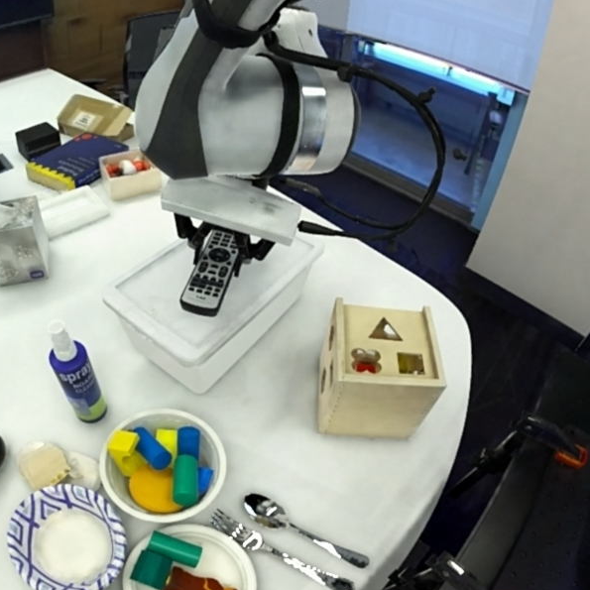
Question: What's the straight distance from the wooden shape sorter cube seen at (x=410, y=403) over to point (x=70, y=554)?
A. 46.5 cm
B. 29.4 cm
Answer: A

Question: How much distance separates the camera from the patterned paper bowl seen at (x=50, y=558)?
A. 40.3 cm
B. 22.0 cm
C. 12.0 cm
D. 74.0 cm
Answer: A

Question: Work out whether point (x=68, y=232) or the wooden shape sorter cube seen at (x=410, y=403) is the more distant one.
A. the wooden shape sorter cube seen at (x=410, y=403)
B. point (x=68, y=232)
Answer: B

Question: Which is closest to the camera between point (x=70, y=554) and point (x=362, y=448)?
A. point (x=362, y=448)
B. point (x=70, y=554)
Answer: B

